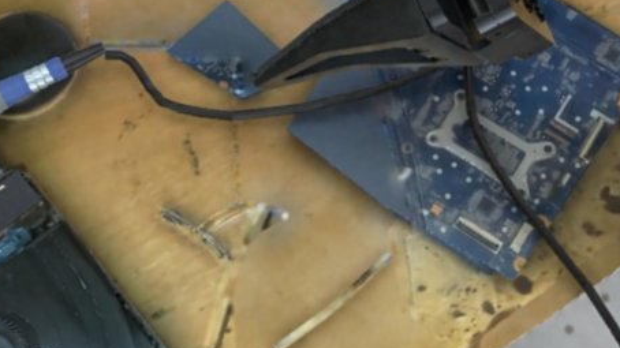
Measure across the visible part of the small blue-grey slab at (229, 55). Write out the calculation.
Physical span ≈ 3.8 cm
Edges: (208, 79), (256, 27)
Span in the image = sqrt((256 - 208)^2 + (79 - 27)^2) = 71 px
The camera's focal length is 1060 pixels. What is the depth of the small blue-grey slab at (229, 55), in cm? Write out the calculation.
Depth = focal length * physical span / span in the image = 1060 * 3.8 / 71 = 56.7 cm
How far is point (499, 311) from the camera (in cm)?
51.7
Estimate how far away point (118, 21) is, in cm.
55.7
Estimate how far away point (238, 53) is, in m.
0.552
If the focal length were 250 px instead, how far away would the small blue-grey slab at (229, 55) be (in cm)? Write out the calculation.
Depth = focal length * physical span / span in the image = 250 * 3.8 / 71 = 13.4 cm
